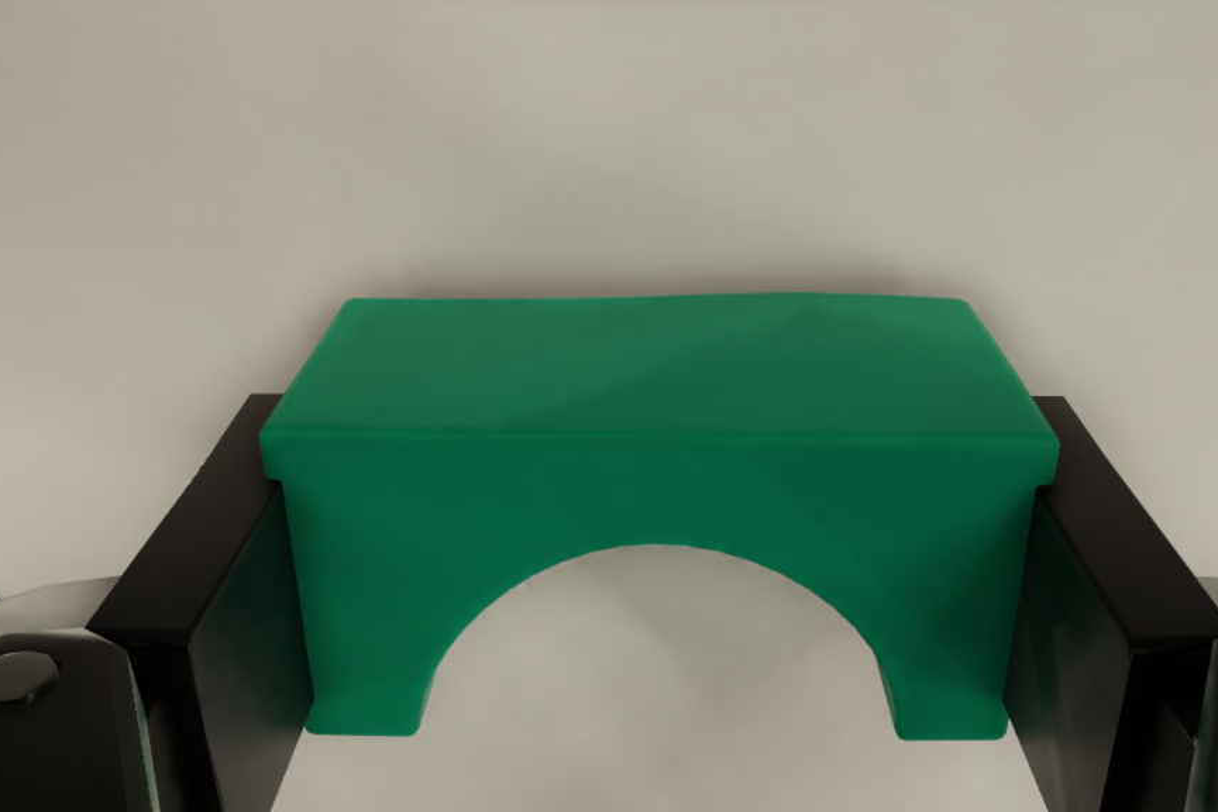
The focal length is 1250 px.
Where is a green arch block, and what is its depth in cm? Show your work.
Location: (671, 410)
Edge pixels: (286, 511), (1031, 517)
Size in pixels = √((1031 − 286)² + (517 − 511)²) = 745 px
Real size ≈ 5.7 cm
Distance = focal length × real size ÷ size in pixels = 1250 × 5.7 ÷ 745 = 9.6 cm
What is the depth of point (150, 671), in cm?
7.6
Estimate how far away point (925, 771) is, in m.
0.15
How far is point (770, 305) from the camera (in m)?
0.12
